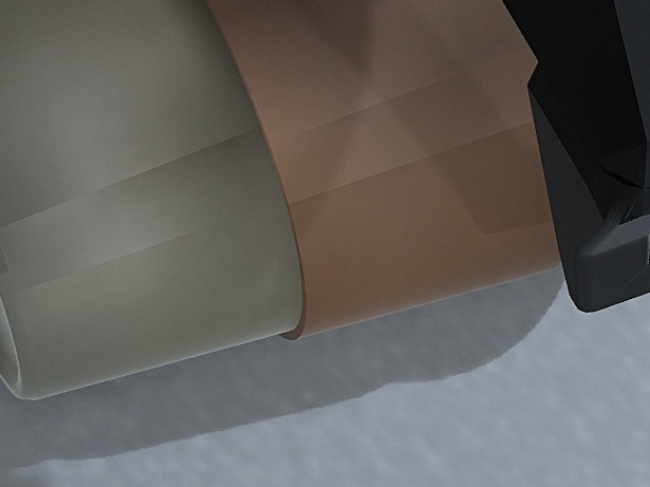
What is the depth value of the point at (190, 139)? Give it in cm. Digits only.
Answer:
43.8
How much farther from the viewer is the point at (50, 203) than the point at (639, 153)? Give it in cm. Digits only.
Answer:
8.3
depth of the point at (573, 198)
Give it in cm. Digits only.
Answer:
38.1
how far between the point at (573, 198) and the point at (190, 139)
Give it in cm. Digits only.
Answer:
7.4
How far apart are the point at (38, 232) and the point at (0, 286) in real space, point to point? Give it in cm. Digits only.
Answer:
0.9
